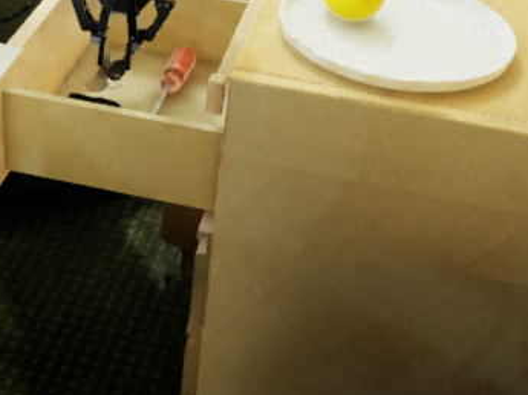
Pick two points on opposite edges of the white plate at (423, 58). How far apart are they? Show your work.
Actual size ≈ 26.6 cm
Edges: (278, 12), (515, 52)
Size in the image = sqrt((515 - 278)^2 + (52 - 12)^2) = 240 px
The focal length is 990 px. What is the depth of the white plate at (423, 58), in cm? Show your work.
Depth = focal length * actual size / size in the image = 990 * 26.6 / 240 = 109.7 cm
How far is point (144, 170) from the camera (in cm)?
114.8
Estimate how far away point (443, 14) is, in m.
1.18
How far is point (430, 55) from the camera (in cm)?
109.4
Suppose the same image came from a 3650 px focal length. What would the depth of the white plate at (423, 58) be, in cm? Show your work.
Depth = focal length * actual size / size in the image = 3650 * 26.6 / 240 = 404.5 cm
